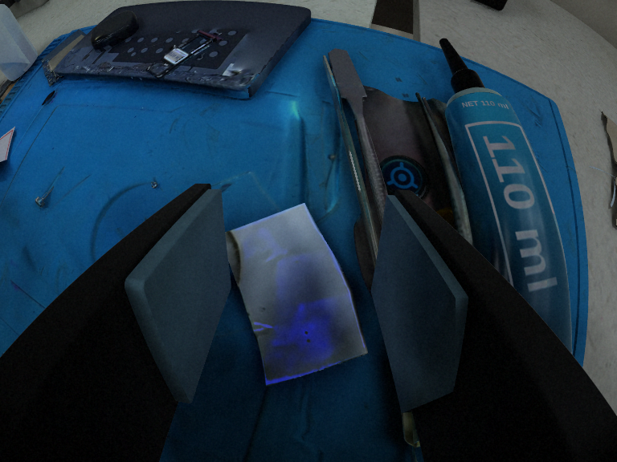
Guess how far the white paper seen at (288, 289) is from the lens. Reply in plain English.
From where the picture was taken, the white paper seen at (288, 289) is about 8.0cm away.

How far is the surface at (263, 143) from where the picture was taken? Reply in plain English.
From where the picture was taken, the surface at (263, 143) is about 10.3cm away.

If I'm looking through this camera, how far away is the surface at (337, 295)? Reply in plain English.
The estimated depth of the surface at (337, 295) from the camera is 7.9cm.

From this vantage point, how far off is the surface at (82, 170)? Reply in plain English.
The camera is separated from the surface at (82, 170) by 10.0cm.

